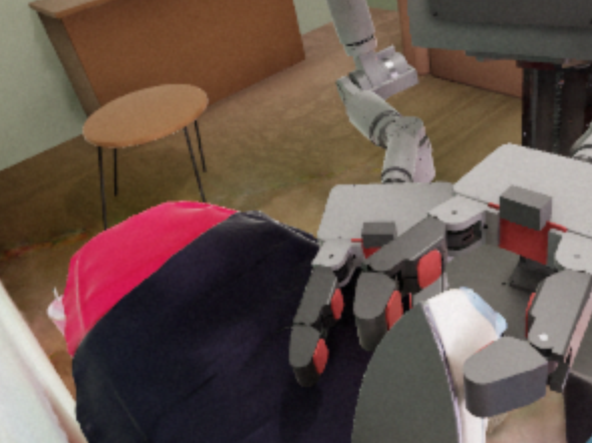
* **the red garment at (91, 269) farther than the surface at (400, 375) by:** 52 cm
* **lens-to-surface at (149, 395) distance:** 72 cm
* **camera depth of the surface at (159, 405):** 70 cm
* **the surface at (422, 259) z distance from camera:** 49 cm
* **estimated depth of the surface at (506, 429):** 58 cm
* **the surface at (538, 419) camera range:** 58 cm
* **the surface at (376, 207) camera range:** 76 cm
